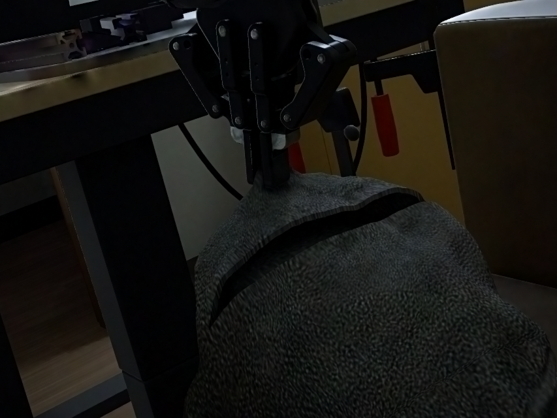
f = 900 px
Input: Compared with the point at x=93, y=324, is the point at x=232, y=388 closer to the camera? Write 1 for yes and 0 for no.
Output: 1
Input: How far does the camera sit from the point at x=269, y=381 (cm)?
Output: ~50.5 cm
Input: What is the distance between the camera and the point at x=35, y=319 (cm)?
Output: ~244.9 cm
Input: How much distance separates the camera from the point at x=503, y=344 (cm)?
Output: ~51.3 cm
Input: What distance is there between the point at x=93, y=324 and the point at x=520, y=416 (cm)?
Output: ~193.1 cm
